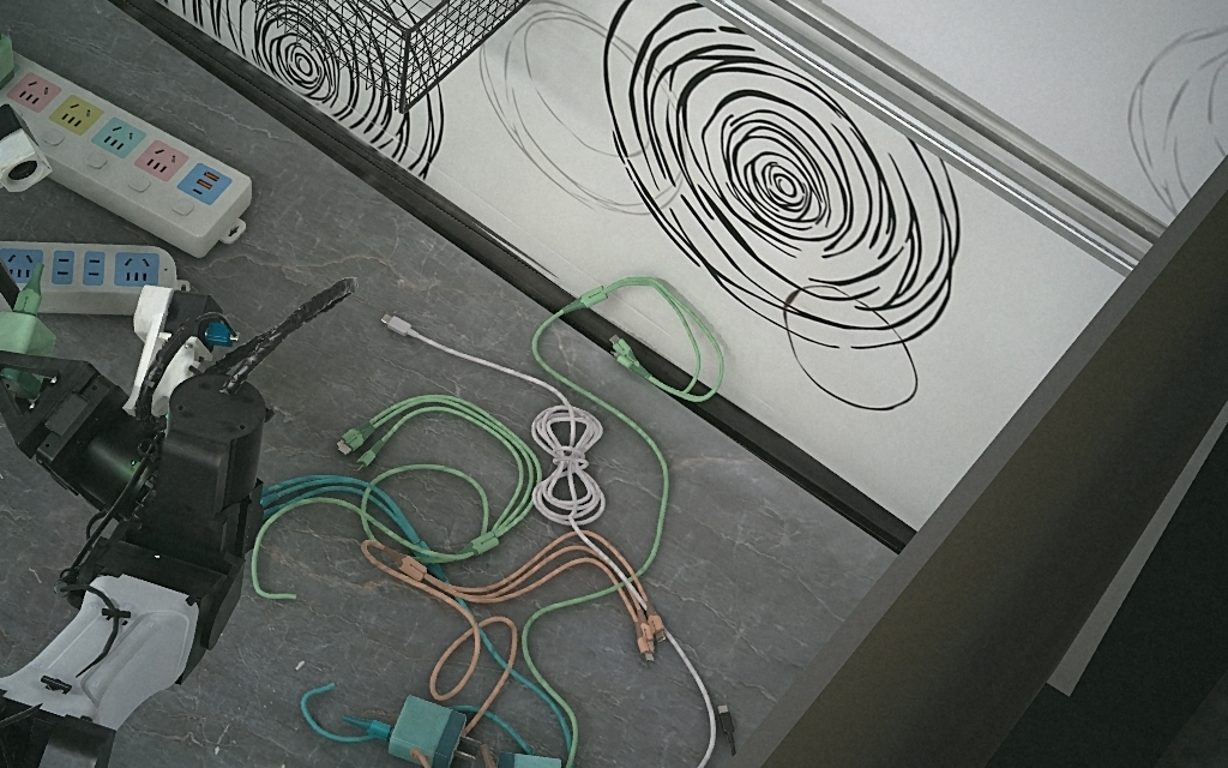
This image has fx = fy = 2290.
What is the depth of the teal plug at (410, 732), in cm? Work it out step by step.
True size ~ 4.4 cm
Edges: (402, 758), (423, 699)
Size in pixels = sqrt((423 - 402)**2 + (758 - 699)**2) = 63 px
Depth = focal length * true size / size in pixels = 2290 * 4.4 / 63 = 159.9 cm
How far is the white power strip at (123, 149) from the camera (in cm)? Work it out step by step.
True size ~ 8.2 cm
Edges: (95, 202), (140, 118)
Size in pixels = sqrt((140 - 95)**2 + (202 - 118)**2) = 95 px
Depth = focal length * true size / size in pixels = 2290 * 8.2 / 95 = 197.7 cm
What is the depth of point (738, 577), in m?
1.773
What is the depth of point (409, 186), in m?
1.985
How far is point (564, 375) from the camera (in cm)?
186.0
